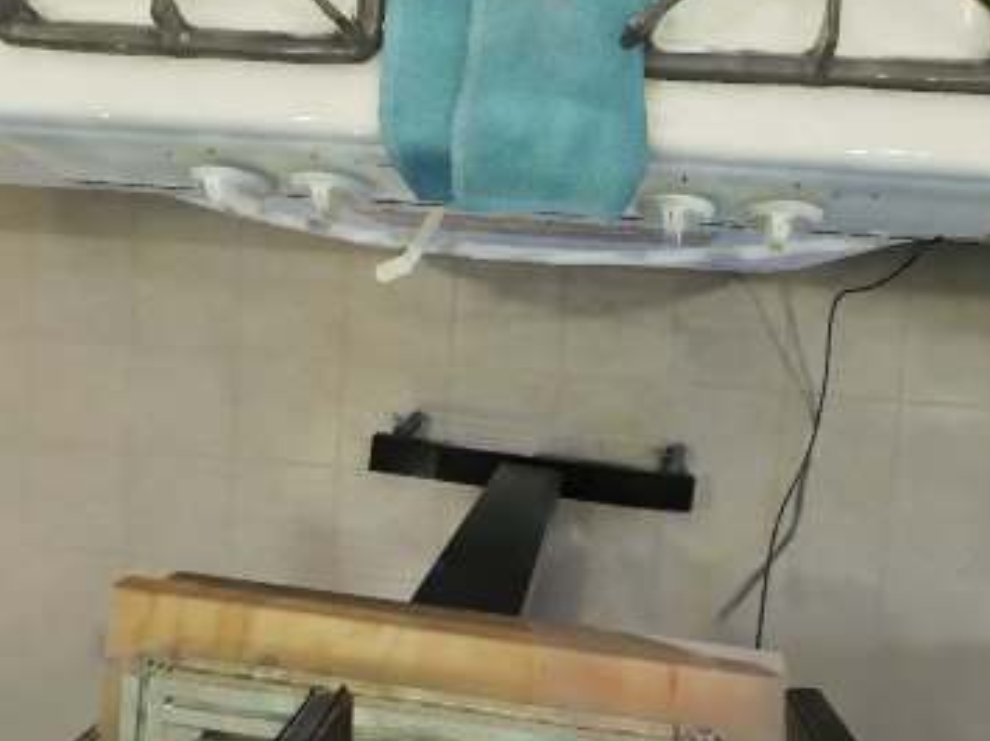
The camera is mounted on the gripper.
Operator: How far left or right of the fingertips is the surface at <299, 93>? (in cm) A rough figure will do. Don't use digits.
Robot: eighteen centimetres to the left
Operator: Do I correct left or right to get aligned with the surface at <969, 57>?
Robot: right
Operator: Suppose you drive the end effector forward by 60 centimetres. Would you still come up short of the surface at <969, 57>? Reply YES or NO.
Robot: NO
